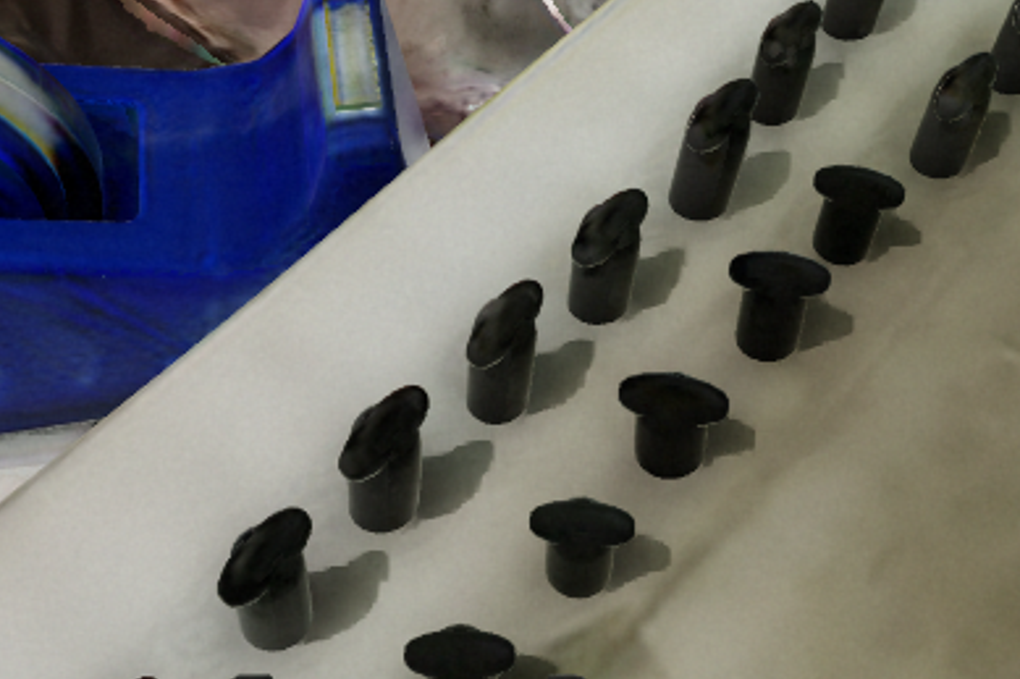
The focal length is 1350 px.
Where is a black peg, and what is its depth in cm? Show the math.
Location: (971, 103)
Opposite edges: (929, 178), (979, 52)
Size in the image = √((979 − 929)² + (178 − 52)²) = 136 px
True size ≈ 2.2 cm
Depth = focal length × true size / size in the image = 1350 × 2.2 / 136 = 21.8 cm
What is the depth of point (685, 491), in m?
0.195
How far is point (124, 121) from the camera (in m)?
0.303
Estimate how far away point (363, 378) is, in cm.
20.6
